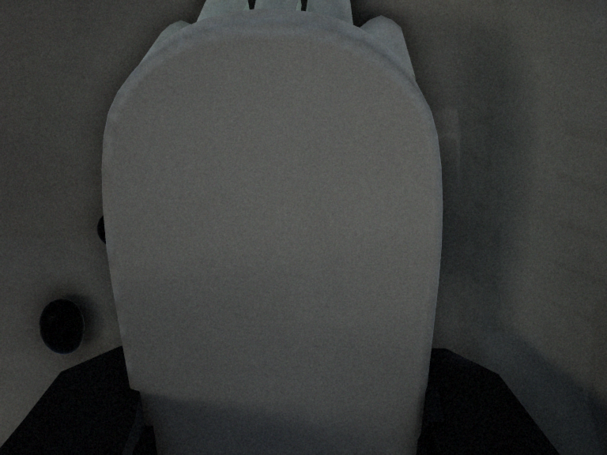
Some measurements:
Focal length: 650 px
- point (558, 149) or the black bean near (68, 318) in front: Point (558, 149)
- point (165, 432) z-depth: 8.0 cm
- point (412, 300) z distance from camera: 7.0 cm
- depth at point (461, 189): 9.3 cm
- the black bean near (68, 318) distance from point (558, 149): 7.4 cm
